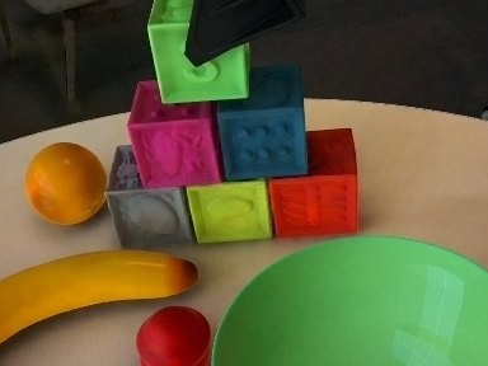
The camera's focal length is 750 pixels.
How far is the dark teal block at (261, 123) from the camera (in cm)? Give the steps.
Physical size ≈ 7.5 cm
Endpoints: (257, 67), (265, 177)
Size in pixels = sqrt((265 - 257)^2 + (177 - 67)^2) = 110 px
Distance = focal length * physical size / size in pixels = 750 * 7.5 / 110 = 51.1 cm
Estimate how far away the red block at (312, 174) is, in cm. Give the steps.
Physical size ≈ 7.5 cm
Endpoints: (310, 130), (316, 234)
Size in pixels = sqrt((316 - 310)^2 + (234 - 130)^2) = 104 px
Distance = focal length * physical size / size in pixels = 750 * 7.5 / 104 = 54.1 cm
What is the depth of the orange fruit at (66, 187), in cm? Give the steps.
Physical size ≈ 6.2 cm
Endpoints: (66, 142), (66, 224)
Size in pixels = 224 - 142 = 82 px
Distance = focal length * physical size / size in pixels = 750 * 6.2 / 82 = 56.7 cm
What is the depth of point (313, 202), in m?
0.512
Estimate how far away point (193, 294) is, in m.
0.503
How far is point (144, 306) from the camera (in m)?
0.499
